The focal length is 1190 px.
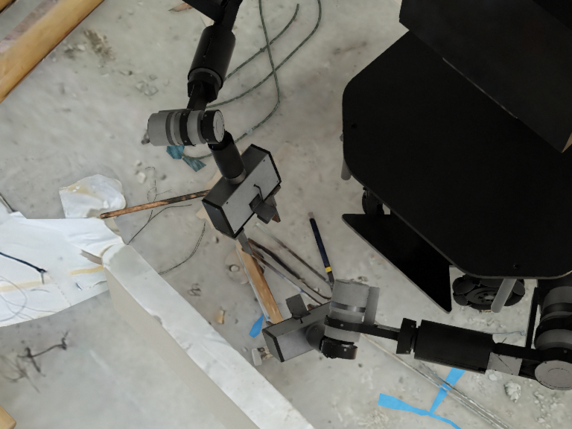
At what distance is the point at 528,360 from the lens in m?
1.766

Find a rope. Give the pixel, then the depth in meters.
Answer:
(191, 160), 2.431 meters

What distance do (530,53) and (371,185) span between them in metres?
0.493

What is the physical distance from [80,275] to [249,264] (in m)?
0.326

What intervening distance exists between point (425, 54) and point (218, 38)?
39.7cm

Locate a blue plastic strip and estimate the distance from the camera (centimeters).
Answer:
(390, 402), 221.5 centimeters

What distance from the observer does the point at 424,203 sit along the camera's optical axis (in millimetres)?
2049

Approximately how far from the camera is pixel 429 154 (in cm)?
209.3

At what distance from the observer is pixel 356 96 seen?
214.3cm

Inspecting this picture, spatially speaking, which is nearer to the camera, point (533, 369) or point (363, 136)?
point (533, 369)

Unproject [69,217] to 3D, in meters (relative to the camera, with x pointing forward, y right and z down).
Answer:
(2.346, -0.427, 0.007)

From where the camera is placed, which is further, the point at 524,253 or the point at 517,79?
the point at 524,253

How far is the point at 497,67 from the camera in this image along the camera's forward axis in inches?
67.92

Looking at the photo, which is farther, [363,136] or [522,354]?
[363,136]

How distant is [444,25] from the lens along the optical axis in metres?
1.758

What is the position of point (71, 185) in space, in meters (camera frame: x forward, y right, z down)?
(2.354, -0.425, -0.057)

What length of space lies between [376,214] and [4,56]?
0.829 meters

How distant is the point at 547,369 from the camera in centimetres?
177.2

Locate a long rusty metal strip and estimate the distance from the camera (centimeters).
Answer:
(182, 198), 236.6 centimeters

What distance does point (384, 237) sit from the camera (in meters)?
2.227

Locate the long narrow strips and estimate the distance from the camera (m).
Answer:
(454, 396), 2.208 m
